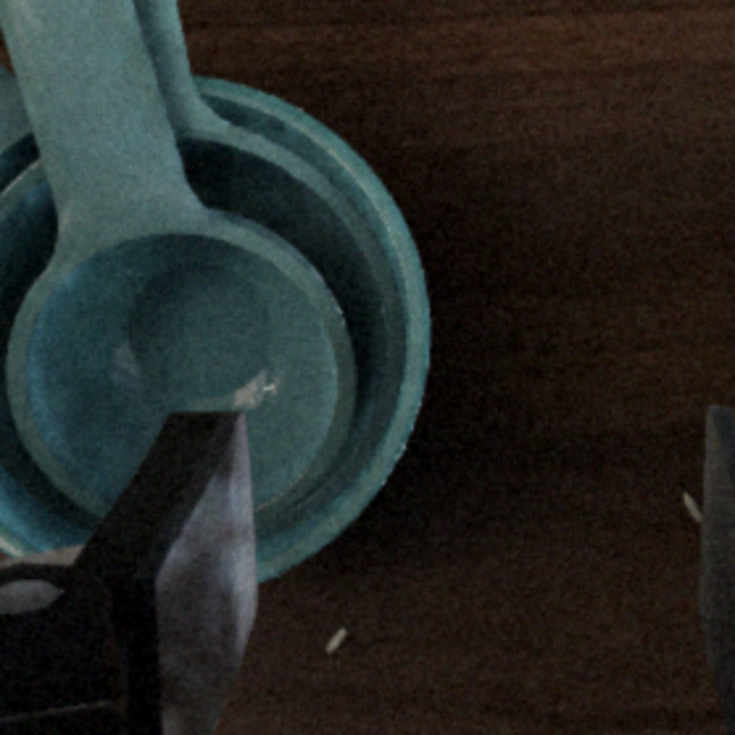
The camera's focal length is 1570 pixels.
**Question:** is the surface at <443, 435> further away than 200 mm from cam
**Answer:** Yes.

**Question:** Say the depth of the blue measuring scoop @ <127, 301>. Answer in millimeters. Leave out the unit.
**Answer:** 316

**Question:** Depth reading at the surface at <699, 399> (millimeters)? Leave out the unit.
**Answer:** 327

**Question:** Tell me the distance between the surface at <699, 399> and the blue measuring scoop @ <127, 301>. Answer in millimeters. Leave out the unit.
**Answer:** 119

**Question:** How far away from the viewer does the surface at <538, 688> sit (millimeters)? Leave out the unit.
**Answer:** 327

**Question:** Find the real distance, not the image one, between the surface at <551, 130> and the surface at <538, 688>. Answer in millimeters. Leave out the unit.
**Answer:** 118

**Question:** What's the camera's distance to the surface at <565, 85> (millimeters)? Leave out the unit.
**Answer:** 334

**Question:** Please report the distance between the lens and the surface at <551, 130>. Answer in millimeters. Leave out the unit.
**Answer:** 334

